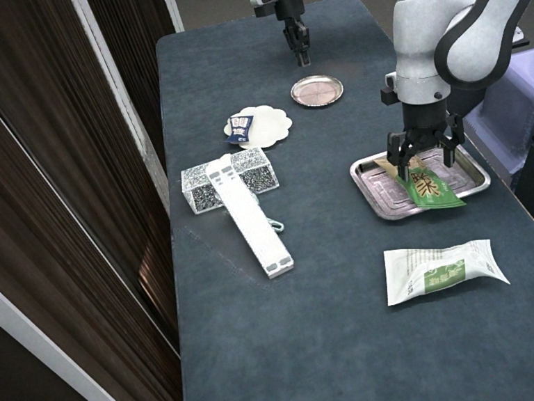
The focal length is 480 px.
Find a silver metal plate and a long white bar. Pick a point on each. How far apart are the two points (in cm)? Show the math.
Silver metal plate: at (308, 88), depth ≈ 126.6 cm
Long white bar: at (245, 206), depth ≈ 92.2 cm
Offset across the image ≈ 34.5 cm
Depth offset = 126.6 - 92.2 = 34.4 cm
Distance = sqrt(offset across the image^2 + depth offset^2) = sqrt(34.5^2 + 34.4^2) = 48.7 cm
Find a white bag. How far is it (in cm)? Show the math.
Location: (461, 260)
Opposite edges: (386, 278), (494, 259)
Span in pixels = sqrt((494 - 386)^2 + (278 - 259)^2) = 110 px
True span ≈ 18.2 cm
Depth = focal length * true span / span in pixels = 480 * 18.2 / 110 = 79.4 cm
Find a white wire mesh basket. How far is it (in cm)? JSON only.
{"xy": [259, 150], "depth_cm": 106.8}
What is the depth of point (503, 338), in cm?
74.4
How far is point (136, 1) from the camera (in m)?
1.809
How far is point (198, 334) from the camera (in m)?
0.821
